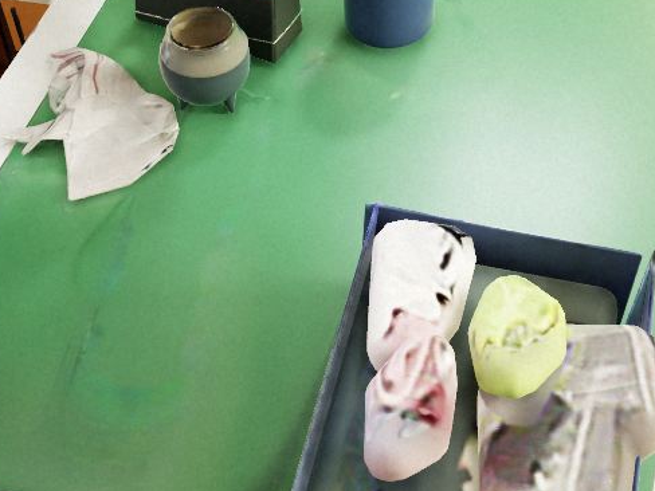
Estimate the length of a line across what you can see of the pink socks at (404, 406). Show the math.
Actual size ≈ 5.4 cm
Endpoints: (365, 405), (454, 408)
Apparent size = √((454 − 365)² + (408 − 405)²) = 89 px
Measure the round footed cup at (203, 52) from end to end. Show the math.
Actual size ≈ 8.8 cm
Endpoints: (201, 105), (206, 6)
Apparent size = √((206 − 201)² + (105 − 6)²) = 99 px
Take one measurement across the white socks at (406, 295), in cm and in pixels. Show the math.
Actual size ≈ 6.5 cm
Endpoints: (369, 293), (465, 300)
Apparent size = √((465 − 369)² + (300 − 293)²) = 96 px
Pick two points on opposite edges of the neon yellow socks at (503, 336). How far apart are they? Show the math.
Actual size ≈ 6.1 cm
Endpoints: (468, 336), (566, 336)
Apparent size = 566 − 468 = 98 px
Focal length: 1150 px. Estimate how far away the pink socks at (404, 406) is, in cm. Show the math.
Depth = focal length × actual size / apparent size = 1150 × 5.4 / 89 = 69.8 cm
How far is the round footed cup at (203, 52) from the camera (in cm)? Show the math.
Depth = focal length × actual size / apparent size = 1150 × 8.8 / 99 = 102.2 cm
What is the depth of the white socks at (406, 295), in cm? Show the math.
Depth = focal length × actual size / apparent size = 1150 × 6.5 / 96 = 77.9 cm
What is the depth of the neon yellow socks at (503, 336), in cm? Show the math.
Depth = focal length × actual size / apparent size = 1150 × 6.1 / 98 = 71.6 cm
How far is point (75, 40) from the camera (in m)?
1.144
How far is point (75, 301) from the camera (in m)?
0.932
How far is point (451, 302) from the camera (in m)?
0.758
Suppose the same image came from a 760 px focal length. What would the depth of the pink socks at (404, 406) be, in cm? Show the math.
Depth = focal length × actual size / apparent size = 760 × 5.4 / 89 = 46.1 cm
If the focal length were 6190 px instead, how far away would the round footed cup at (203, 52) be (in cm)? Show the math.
Depth = focal length × actual size / apparent size = 6190 × 8.8 / 99 = 550.2 cm
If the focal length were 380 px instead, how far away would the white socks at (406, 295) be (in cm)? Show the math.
Depth = focal length × actual size / apparent size = 380 × 6.5 / 96 = 25.7 cm
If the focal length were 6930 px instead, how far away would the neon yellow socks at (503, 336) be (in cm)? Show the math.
Depth = focal length × actual size / apparent size = 6930 × 6.1 / 98 = 431.4 cm
